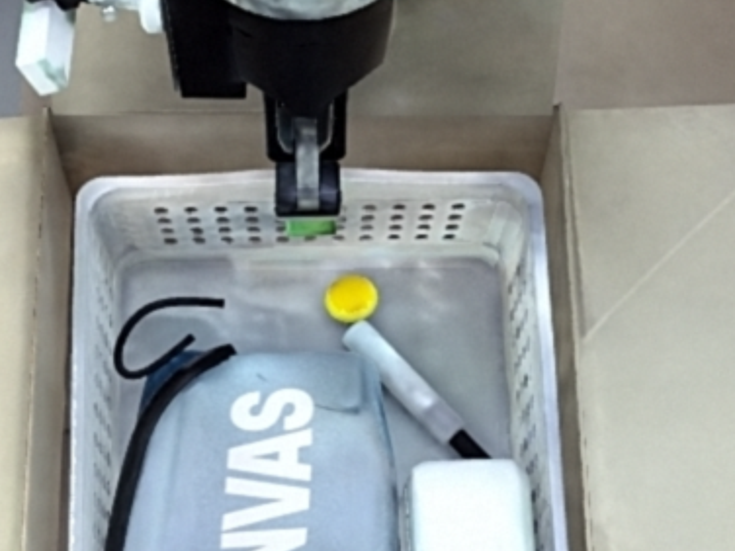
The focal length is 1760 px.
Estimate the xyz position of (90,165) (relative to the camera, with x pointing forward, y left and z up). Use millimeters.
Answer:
(886, 138, 55)

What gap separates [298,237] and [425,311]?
2.83 inches

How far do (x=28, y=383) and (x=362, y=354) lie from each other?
0.161 m

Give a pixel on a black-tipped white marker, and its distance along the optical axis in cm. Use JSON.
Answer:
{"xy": [368, 342], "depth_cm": 83.8}

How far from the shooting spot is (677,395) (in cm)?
77.9

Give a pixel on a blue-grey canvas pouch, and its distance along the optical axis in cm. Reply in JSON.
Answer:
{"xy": [217, 536], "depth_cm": 76.1}

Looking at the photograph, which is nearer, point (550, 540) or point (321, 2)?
point (321, 2)

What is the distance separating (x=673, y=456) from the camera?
767mm

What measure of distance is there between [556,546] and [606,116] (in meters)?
0.215

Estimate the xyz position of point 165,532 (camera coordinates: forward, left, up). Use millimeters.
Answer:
(765, 88, -112)

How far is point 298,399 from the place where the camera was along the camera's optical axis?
0.794 meters

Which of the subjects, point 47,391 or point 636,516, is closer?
point 636,516

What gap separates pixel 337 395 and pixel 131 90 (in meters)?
0.174

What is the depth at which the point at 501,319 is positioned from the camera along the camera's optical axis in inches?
33.89

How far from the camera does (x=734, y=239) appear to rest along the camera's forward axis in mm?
811

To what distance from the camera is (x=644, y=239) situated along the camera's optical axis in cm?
81.3

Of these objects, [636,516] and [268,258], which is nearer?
[636,516]

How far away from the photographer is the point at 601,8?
3.237 ft

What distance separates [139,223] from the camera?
0.836 metres
